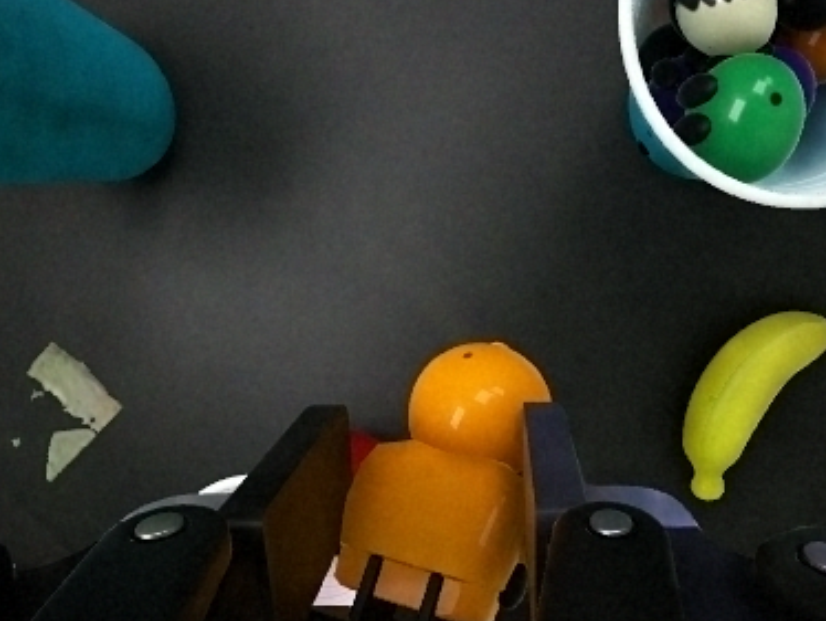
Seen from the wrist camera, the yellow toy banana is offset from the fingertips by 10.3 centimetres to the right.
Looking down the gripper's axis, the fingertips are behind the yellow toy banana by 13.4 centimetres.
